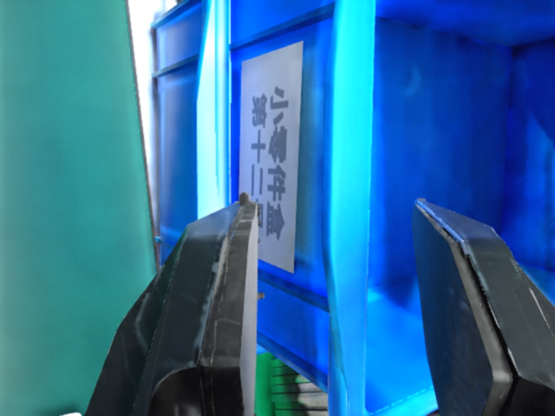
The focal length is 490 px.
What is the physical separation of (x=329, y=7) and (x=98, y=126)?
11.7 centimetres

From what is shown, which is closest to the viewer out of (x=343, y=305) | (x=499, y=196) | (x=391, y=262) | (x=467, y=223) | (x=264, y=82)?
(x=467, y=223)

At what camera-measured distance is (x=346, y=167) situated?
10.2 centimetres

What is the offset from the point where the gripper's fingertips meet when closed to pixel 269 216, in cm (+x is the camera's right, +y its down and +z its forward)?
(-1.4, 0.2, 3.0)

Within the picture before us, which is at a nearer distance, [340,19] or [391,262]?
[340,19]

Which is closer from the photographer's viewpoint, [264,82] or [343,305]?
[343,305]

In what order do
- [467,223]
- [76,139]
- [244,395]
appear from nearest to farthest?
[244,395]
[467,223]
[76,139]

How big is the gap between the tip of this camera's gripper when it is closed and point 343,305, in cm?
2.1

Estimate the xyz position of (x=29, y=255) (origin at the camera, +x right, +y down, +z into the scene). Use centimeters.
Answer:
(-9.2, 1.8, 18.3)

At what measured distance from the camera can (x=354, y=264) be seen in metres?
0.107

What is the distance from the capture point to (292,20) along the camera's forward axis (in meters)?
0.121

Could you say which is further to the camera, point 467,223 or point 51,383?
point 51,383

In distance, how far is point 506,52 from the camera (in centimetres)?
24.6

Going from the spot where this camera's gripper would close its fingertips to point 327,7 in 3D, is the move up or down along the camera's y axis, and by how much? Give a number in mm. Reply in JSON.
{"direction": "up", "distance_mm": 44}

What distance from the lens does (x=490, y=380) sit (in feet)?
0.192

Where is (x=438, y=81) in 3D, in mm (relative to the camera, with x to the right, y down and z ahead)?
(71, -55, 217)

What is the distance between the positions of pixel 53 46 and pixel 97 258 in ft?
0.268

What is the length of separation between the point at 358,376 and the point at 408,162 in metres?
0.121

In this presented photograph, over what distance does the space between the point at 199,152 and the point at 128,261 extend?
7.8 cm

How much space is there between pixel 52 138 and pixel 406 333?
0.473 feet

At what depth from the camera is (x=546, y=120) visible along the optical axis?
23.9 centimetres

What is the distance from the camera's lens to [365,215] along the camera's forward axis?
107 mm

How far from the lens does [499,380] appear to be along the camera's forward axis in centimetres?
5.7

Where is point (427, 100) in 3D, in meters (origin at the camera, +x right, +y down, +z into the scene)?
(0.065, -0.046, 0.214)

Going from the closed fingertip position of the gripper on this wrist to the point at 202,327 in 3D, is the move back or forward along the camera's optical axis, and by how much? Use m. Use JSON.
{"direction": "back", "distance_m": 0.045}

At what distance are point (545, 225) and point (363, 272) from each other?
17.6 centimetres

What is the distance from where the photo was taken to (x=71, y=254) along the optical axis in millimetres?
191
